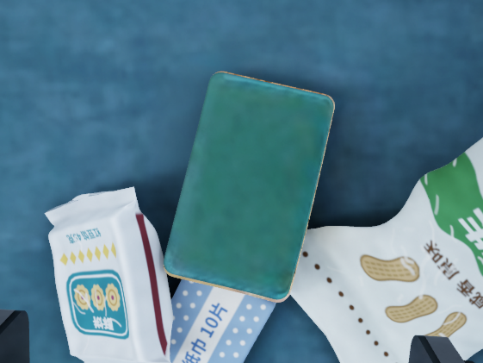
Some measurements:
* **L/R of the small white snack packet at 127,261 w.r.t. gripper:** Left
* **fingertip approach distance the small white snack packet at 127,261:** 0.167 meters
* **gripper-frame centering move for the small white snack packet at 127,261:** 0.056 meters to the left / 0.033 meters down
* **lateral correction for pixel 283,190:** Right
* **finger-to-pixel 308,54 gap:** 0.245 meters
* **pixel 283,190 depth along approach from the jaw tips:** 0.183 meters
